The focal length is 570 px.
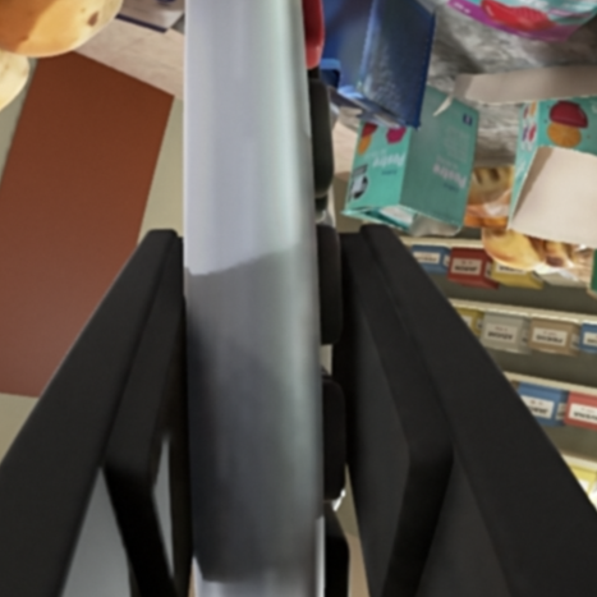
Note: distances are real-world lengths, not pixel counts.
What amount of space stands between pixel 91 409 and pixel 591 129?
492 mm

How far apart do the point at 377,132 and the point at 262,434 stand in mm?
536

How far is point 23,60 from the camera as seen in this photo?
0.357 m

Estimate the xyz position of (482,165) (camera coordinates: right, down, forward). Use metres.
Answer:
(0.228, -0.161, 0.661)

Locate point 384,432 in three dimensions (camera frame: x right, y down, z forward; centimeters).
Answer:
(0.7, 1.1, 4.4)

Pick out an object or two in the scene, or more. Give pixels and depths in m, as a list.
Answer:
- blue tape dispenser (380, 73): 0.349 m
- open cardboard box (591, 141): 0.424 m
- long grey slab (248, 217): 0.052 m

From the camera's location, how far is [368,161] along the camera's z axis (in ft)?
1.803

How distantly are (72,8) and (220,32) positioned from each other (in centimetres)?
29.7

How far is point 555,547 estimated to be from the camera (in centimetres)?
2.7

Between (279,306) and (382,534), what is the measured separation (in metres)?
0.022

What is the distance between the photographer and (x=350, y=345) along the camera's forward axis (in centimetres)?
6.1

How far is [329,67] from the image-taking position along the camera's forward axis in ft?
1.232

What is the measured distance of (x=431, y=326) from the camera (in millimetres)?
48

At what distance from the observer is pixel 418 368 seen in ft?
0.144

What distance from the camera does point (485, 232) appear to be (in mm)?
748
